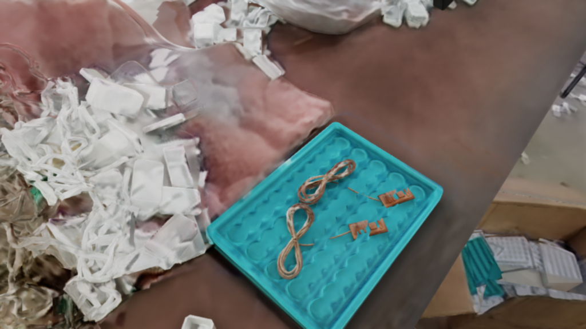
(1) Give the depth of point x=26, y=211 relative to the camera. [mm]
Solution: 199 mm from the camera.
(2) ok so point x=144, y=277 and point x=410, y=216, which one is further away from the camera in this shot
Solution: Point x=410, y=216 is more distant.
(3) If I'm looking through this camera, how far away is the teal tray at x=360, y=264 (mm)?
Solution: Looks like 222 mm.
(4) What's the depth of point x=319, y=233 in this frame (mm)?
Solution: It's roughly 231 mm from the lens.
